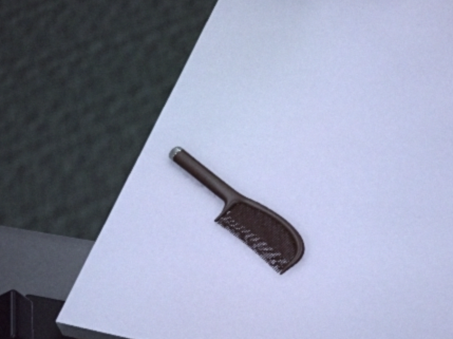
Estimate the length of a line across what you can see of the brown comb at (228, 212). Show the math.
True span: about 4.3 cm
Edge pixels: (219, 224), (243, 195)
Apparent span = sqrt((243 - 219)^2 + (224 - 195)^2) = 38 px
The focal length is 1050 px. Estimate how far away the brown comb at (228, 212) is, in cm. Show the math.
Depth = focal length * true span / apparent span = 1050 * 4.3 / 38 = 118.8 cm
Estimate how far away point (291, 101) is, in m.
1.246
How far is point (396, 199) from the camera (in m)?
1.132
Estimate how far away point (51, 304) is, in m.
1.644
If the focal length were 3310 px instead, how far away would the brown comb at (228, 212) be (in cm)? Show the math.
Depth = focal length * true span / apparent span = 3310 * 4.3 / 38 = 374.6 cm
